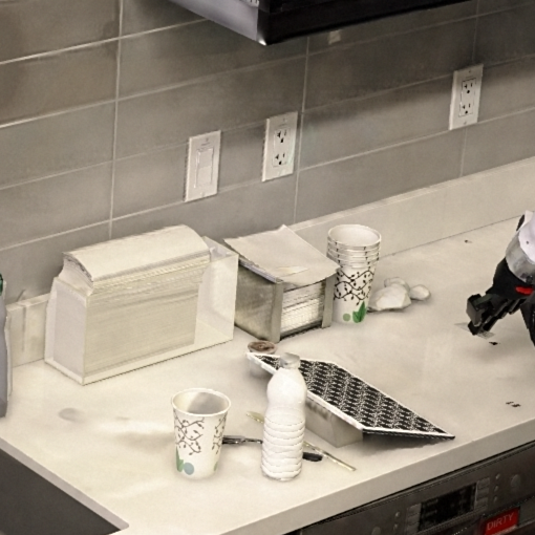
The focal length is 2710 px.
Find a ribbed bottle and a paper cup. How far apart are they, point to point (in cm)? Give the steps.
Ribbed bottle: pixel (287, 443), depth ≈ 397.8 cm
Paper cup: pixel (196, 439), depth ≈ 396.0 cm
Offset in the image plane ≈ 13.3 cm
Depth offset = 397.8 - 396.0 = 1.8 cm
Distance = sqrt(offset in the image plane^2 + depth offset^2) = sqrt(13.3^2 + 1.8^2) = 13.4 cm
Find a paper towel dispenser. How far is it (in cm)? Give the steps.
Location: (102, 335)
Opposite edges: (45, 337), (236, 285)
Size in the image = sqrt((236 - 45)^2 + (337 - 285)^2) = 198 px
Real size ≈ 32.6 cm
Depth = focal length * real size / size in the image = 2710 * 32.6 / 198 = 446.2 cm
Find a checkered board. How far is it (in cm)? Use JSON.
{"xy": [345, 399], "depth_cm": 416.6}
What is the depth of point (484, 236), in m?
4.91
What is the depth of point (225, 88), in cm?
439.7
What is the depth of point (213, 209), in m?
4.48
